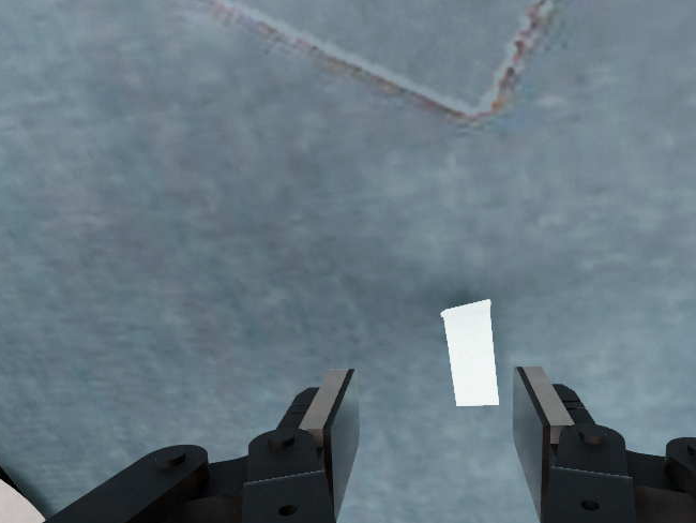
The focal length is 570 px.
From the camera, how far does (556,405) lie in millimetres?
119

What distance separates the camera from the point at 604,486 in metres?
0.078

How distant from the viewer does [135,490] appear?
99 millimetres

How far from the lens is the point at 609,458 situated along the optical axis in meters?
0.094

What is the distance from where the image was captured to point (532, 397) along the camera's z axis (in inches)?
4.88

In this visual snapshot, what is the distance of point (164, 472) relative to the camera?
10.4cm

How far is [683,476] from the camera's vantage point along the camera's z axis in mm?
90

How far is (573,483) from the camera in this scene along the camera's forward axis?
0.080m

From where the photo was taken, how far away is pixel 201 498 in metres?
0.104
